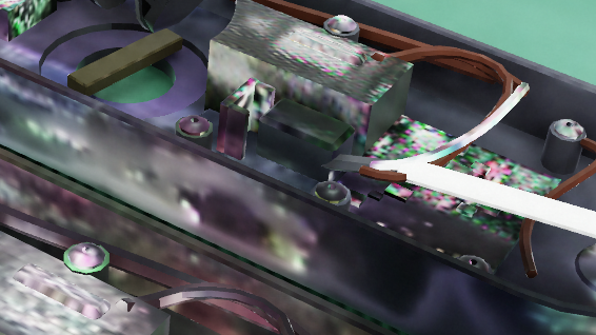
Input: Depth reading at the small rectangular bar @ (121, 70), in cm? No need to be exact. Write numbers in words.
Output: Thirty-one centimetres
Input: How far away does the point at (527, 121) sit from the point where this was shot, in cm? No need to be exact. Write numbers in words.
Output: Thirty-one centimetres
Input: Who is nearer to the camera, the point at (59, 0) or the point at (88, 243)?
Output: The point at (88, 243)
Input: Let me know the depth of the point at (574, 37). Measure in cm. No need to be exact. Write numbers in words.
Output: Thirty-six centimetres
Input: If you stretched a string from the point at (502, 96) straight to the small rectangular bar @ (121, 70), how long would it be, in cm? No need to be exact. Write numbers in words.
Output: Eight centimetres
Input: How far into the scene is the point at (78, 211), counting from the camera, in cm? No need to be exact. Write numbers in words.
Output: Twenty-five centimetres
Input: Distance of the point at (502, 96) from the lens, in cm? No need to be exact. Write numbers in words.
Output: Twenty-nine centimetres
